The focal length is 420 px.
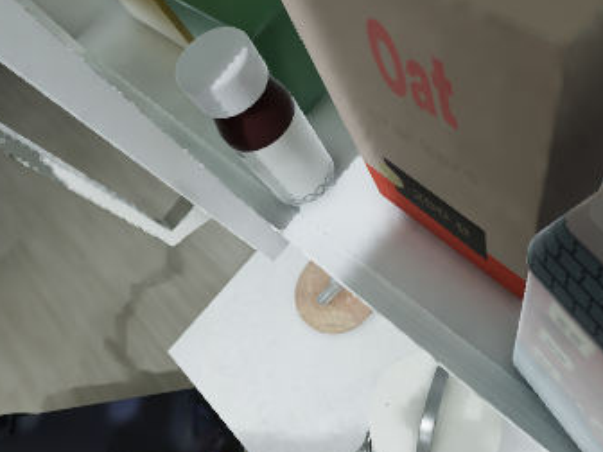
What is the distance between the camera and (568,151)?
0.109 meters

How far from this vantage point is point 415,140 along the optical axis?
0.165m

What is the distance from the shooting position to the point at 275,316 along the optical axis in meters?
0.905

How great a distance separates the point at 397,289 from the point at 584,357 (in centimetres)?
16.3

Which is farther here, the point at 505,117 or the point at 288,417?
the point at 288,417

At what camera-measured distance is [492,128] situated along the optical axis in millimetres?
114

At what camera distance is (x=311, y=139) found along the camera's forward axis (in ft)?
0.901

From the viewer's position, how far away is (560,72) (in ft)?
0.261

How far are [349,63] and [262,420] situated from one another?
2.609ft

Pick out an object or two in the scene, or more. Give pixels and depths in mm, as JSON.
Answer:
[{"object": "small bottle", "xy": [298, 151], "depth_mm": 266}]

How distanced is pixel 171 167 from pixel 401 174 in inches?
4.51

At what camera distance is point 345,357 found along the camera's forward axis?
797 mm

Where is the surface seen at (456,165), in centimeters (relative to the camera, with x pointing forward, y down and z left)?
(15.2, -2.2, -6.0)

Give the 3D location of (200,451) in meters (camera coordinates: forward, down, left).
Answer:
(1.028, 0.550, 0.230)

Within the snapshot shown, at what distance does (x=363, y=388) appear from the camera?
0.755m

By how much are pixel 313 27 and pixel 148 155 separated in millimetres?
99

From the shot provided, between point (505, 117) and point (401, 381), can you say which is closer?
point (505, 117)
